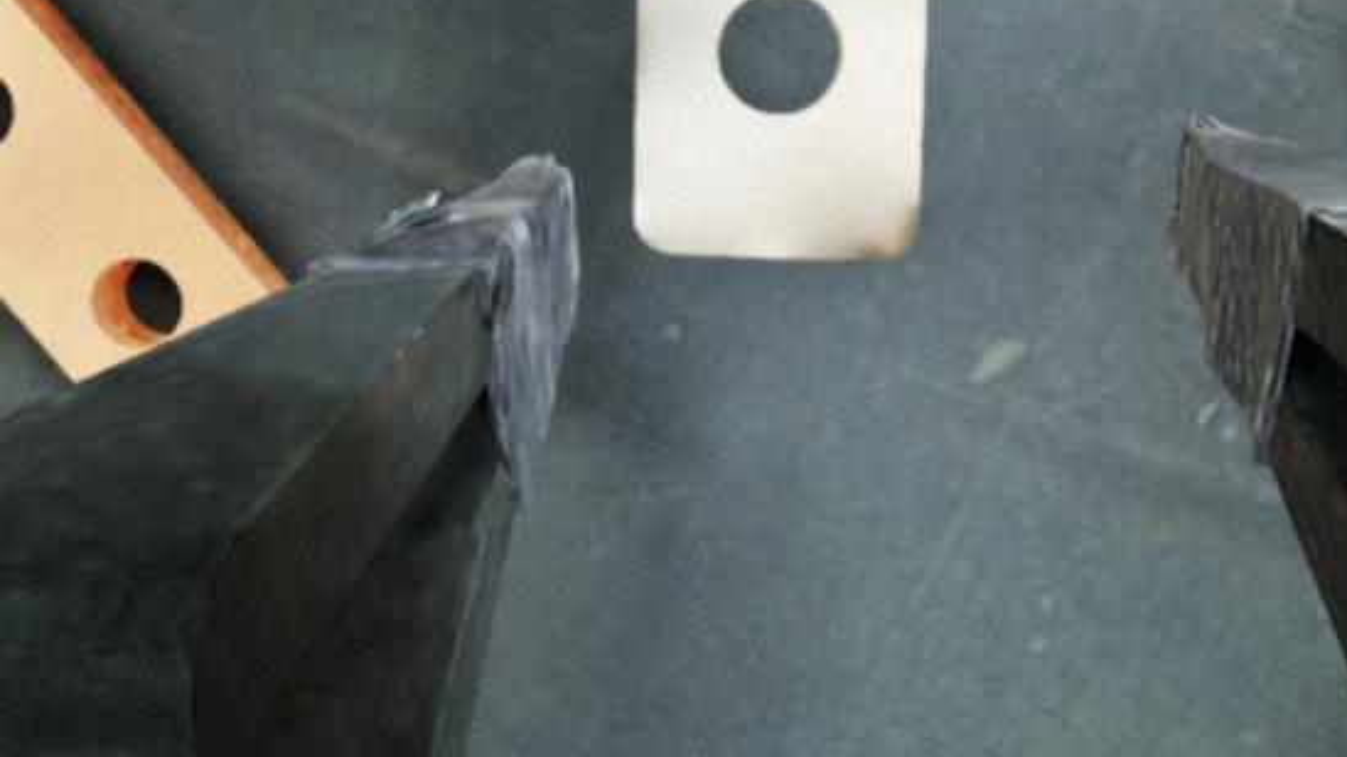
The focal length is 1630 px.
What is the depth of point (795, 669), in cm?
25.8
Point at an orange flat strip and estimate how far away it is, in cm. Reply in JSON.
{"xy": [92, 57], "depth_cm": 23.8}
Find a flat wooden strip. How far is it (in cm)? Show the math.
Position in the image: (846, 170)
Opposite edges: (636, 12), (926, 19)
Size in the image = sqrt((926 - 636)^2 + (19 - 12)^2) = 290 px
Actual size: about 3.0 cm
Depth = focal length * actual size / size in the image = 1630 * 3.0 / 290 = 16.9 cm
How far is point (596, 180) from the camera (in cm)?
24.6
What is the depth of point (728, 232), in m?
0.172
